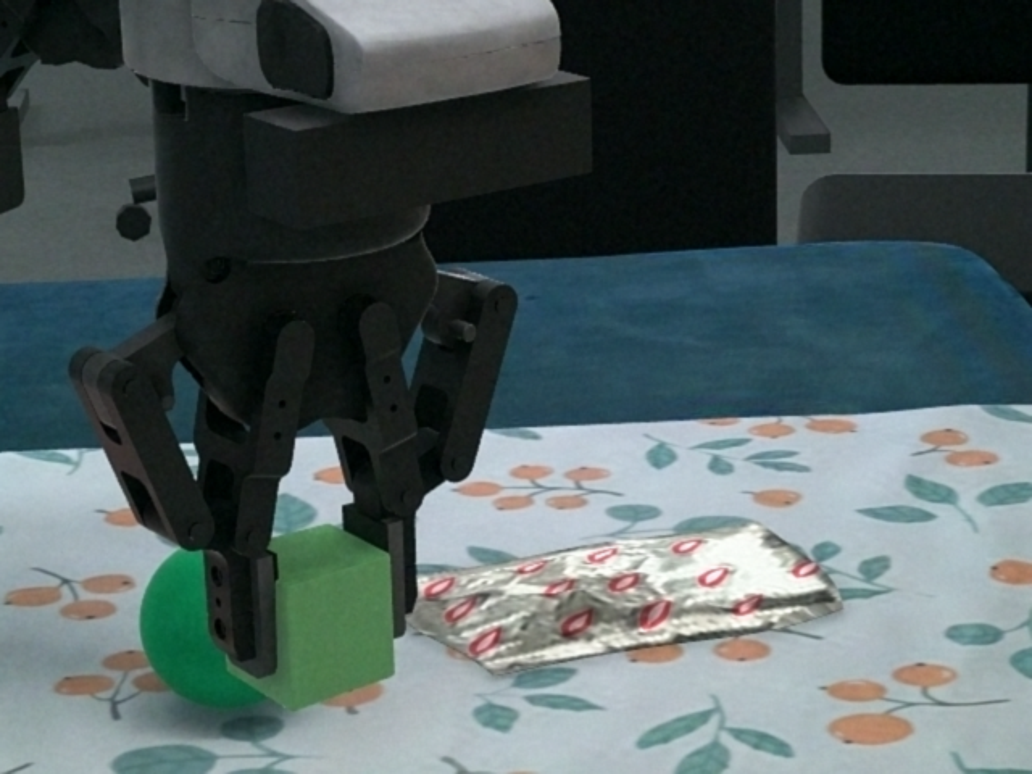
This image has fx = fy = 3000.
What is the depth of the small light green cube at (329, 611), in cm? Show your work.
True span ≈ 5.4 cm
Edges: (292, 710), (358, 538)
Apparent span = √((358 − 292)² + (710 − 538)²) = 184 px
Depth = focal length × true span / apparent span = 3000 × 5.4 / 184 = 88.0 cm
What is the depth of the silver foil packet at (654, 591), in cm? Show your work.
True span ≈ 16.4 cm
Edges: (418, 630), (817, 565)
Apparent span = √((817 − 418)² + (630 − 565)²) = 404 px
Depth = focal length × true span / apparent span = 3000 × 16.4 / 404 = 121.8 cm
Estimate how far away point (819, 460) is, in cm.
131.3
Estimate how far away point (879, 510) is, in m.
1.251
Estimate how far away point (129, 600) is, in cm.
118.0
